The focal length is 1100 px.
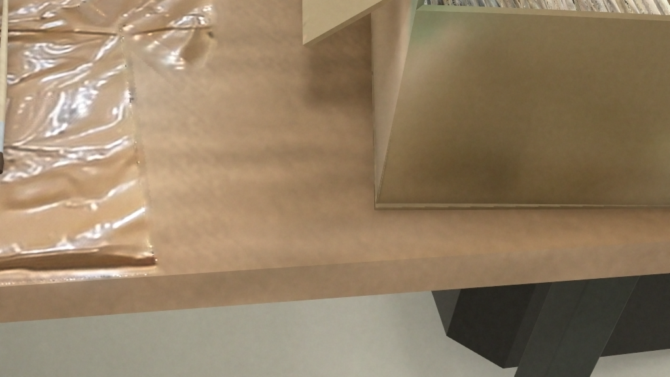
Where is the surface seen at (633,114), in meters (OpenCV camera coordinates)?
(0.176, -0.043, 0.649)

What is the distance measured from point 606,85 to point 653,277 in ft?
2.645

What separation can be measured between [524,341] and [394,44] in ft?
2.759

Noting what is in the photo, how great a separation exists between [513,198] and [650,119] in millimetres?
97

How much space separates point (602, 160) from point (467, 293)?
758 millimetres

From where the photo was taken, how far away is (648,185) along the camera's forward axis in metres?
0.696

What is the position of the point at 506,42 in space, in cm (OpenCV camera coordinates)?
(9.4, -8.0, 59.9)

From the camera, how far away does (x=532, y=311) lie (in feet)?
4.523

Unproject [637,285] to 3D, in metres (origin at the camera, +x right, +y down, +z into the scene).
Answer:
(0.382, 0.123, 1.386)

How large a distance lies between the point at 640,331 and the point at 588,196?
2.730ft

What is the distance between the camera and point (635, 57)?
0.616 m

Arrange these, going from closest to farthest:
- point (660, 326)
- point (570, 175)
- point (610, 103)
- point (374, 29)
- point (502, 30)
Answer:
point (502, 30) < point (610, 103) < point (570, 175) < point (374, 29) < point (660, 326)

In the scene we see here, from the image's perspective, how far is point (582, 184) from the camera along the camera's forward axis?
689mm

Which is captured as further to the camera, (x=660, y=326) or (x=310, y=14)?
(x=660, y=326)

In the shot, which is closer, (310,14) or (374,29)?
(310,14)

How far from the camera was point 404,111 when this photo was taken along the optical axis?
0.630 meters

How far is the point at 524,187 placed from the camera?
0.686 metres

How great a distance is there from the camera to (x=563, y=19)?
59.2 cm

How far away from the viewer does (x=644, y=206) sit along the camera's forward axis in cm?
70.9

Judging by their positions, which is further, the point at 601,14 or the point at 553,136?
the point at 553,136

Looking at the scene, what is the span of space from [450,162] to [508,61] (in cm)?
8.1

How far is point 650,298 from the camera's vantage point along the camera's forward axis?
1.415 meters

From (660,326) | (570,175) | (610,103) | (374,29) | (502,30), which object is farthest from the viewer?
(660,326)
